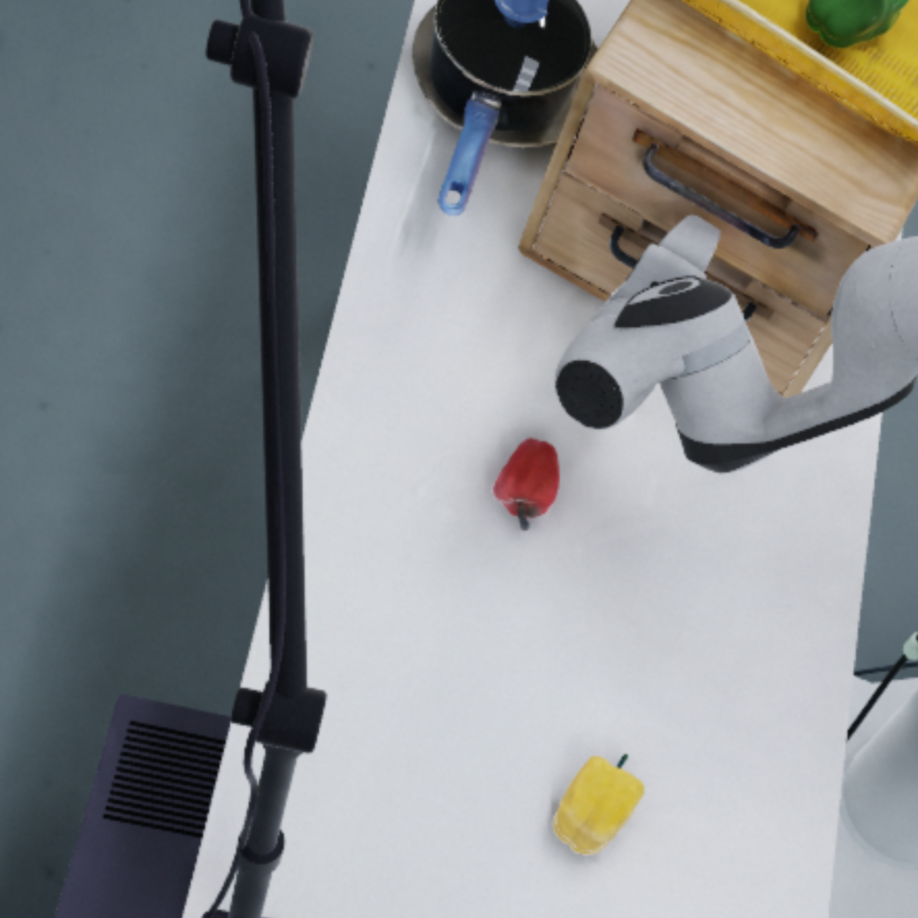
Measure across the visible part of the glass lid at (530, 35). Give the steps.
True size ≈ 17.4 cm
Opposite edges: (436, 4), (590, 55)
Size in the image = sqrt((590 - 436)^2 + (55 - 4)^2) = 162 px
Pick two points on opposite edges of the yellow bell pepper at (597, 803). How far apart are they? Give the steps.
True size ≈ 8.9 cm
Opposite edges: (564, 843), (624, 771)
Size in the image = sqrt((624 - 564)^2 + (843 - 771)^2) = 94 px
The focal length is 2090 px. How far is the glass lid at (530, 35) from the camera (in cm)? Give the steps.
Depth = focal length * true size / size in the image = 2090 * 17.4 / 162 = 224.5 cm
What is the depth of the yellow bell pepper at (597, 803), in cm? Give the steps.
Depth = focal length * true size / size in the image = 2090 * 8.9 / 94 = 197.9 cm
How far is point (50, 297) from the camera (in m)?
2.928
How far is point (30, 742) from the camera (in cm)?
266.0
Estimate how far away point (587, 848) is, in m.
1.968
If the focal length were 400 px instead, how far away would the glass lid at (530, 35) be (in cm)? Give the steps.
Depth = focal length * true size / size in the image = 400 * 17.4 / 162 = 43.0 cm
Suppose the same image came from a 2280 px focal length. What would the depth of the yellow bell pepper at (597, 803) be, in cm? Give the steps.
Depth = focal length * true size / size in the image = 2280 * 8.9 / 94 = 215.9 cm
